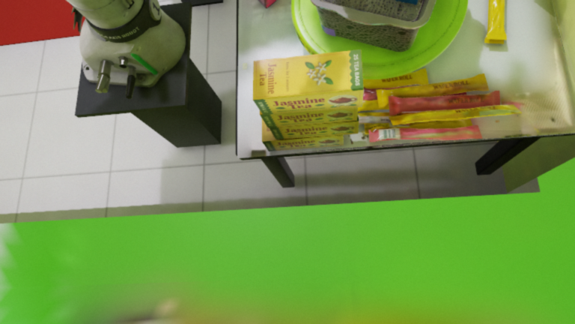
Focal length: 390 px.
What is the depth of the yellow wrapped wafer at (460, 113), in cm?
63.4
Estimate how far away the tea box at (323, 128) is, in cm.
64.2
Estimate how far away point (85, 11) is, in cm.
62.4
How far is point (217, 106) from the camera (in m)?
1.14
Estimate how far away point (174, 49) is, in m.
0.78
